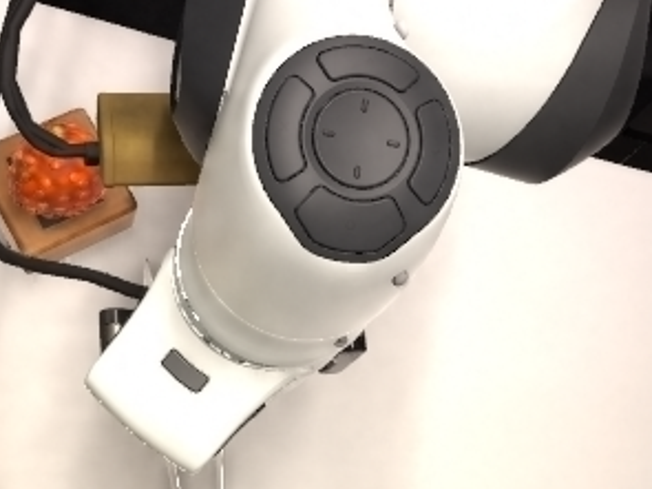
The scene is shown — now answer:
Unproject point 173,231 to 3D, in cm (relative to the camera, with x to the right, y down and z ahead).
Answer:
(-11.3, -0.9, 85.4)

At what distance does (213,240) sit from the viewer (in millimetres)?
400

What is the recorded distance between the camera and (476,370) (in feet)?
2.862

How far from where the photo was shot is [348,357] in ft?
2.015

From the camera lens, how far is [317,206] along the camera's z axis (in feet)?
1.174

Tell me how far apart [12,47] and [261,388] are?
0.194m

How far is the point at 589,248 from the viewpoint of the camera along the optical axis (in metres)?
0.928

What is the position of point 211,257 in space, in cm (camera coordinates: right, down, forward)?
(-4.1, 0.5, 40.9)

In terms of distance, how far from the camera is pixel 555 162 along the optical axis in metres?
0.459

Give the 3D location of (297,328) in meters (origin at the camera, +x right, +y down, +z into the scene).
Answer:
(-0.010, 0.030, 0.414)

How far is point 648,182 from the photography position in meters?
0.961

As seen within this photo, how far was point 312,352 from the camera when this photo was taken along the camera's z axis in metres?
0.461

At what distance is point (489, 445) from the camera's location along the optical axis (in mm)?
855
